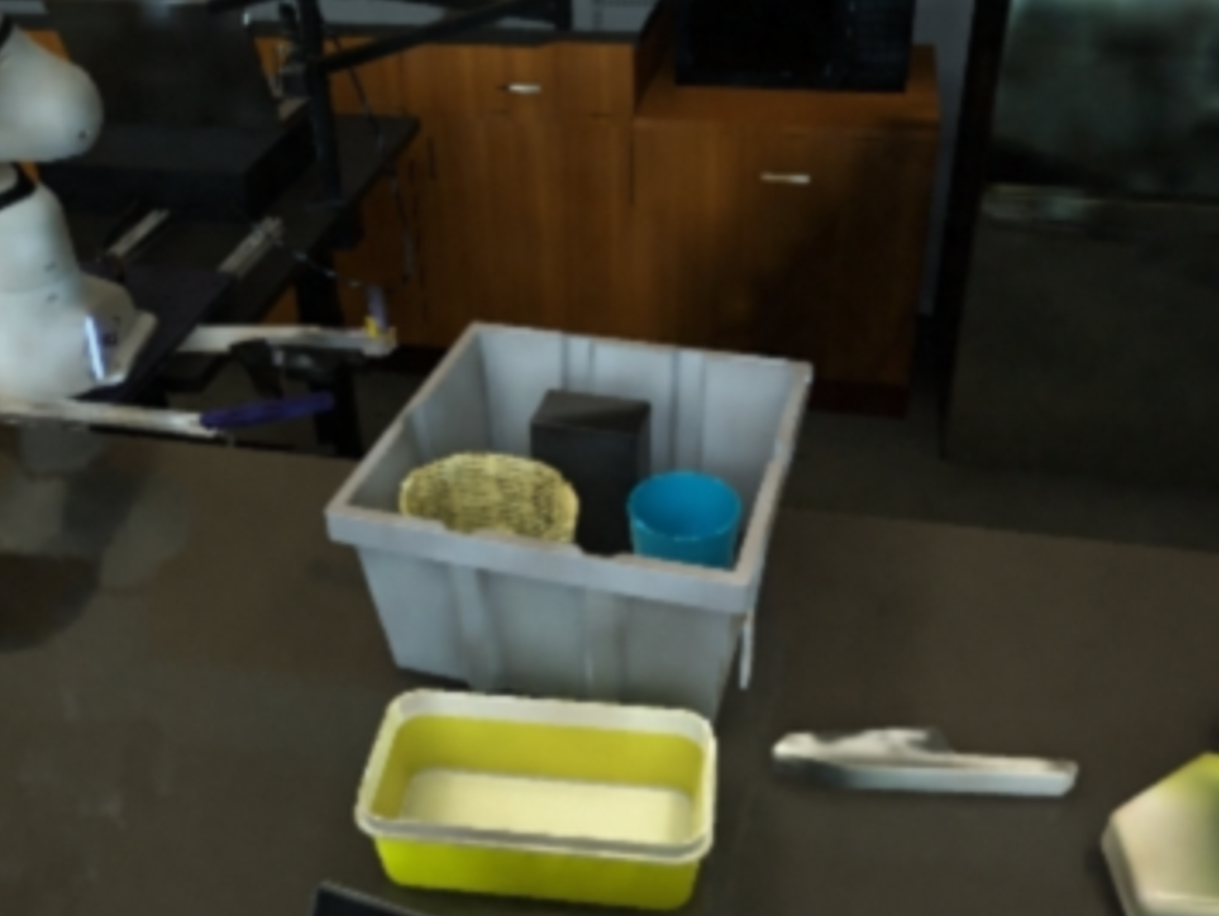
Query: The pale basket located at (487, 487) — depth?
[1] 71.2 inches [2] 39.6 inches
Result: [2] 39.6 inches
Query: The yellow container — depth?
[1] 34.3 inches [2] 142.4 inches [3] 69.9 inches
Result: [1] 34.3 inches
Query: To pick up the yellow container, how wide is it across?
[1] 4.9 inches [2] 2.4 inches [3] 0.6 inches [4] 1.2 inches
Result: [1] 4.9 inches
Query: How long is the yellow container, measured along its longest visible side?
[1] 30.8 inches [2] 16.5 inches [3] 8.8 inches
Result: [3] 8.8 inches
